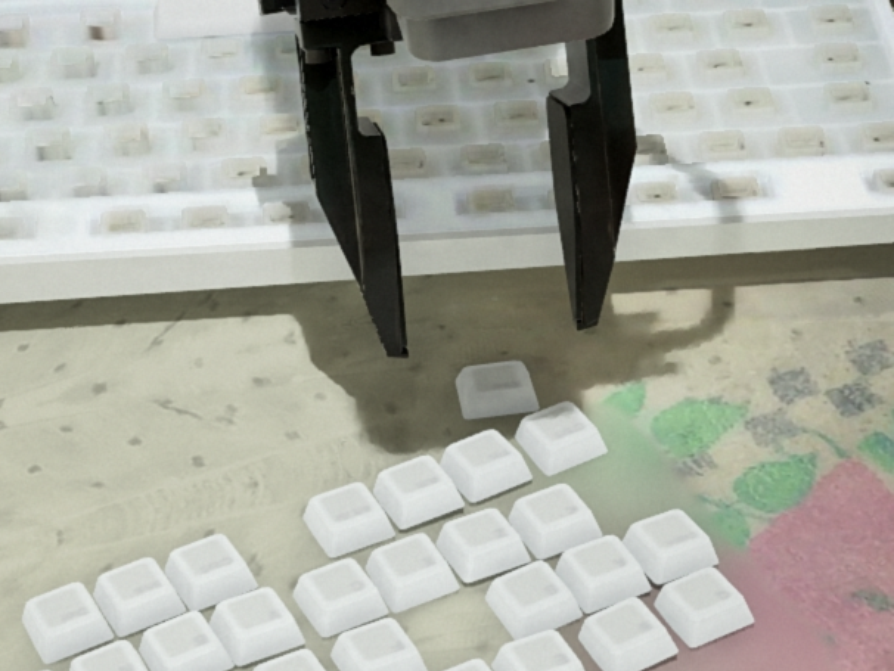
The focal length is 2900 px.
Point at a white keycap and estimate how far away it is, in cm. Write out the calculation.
Location: (502, 395)
Opposite edges: (458, 394), (532, 384)
Size in the image = √((532 − 458)² + (394 − 384)²) = 75 px
True size ≈ 1.7 cm
Depth = focal length × true size / size in the image = 2900 × 1.7 / 75 = 65.7 cm
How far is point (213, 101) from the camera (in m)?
0.74
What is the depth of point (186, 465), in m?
0.66
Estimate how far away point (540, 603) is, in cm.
61.4
